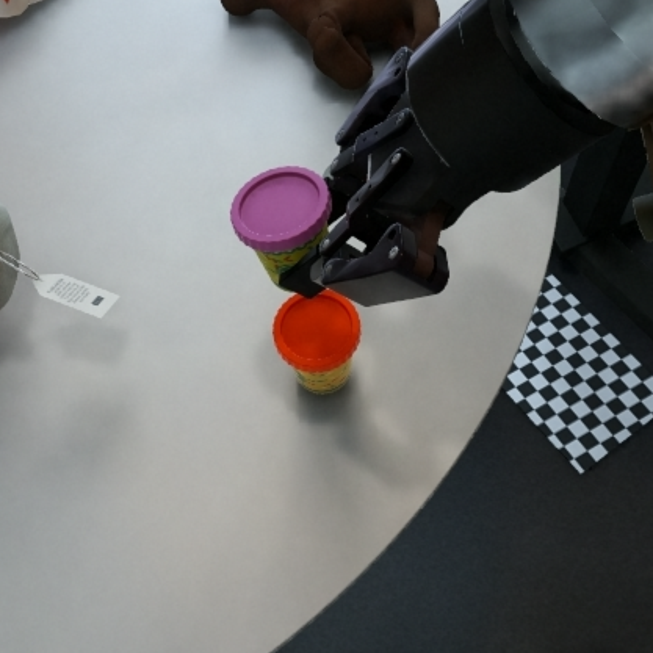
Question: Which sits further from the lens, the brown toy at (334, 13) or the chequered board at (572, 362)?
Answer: chequered board

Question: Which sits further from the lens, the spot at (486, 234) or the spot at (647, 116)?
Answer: spot at (486, 234)

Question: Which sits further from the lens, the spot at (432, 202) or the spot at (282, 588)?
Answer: spot at (282, 588)

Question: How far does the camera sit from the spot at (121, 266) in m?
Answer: 0.528

